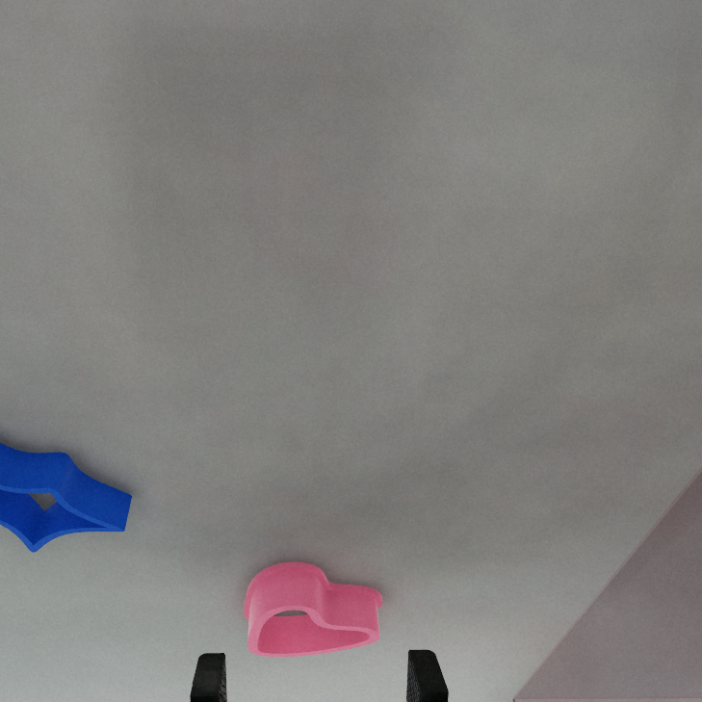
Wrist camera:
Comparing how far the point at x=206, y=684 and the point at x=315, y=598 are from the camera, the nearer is the point at x=206, y=684.
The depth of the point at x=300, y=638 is 23 cm.
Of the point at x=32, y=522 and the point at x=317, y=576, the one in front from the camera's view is the point at x=32, y=522.
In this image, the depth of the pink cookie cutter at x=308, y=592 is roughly 20 cm.
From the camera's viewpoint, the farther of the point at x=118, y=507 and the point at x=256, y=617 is the point at x=256, y=617.
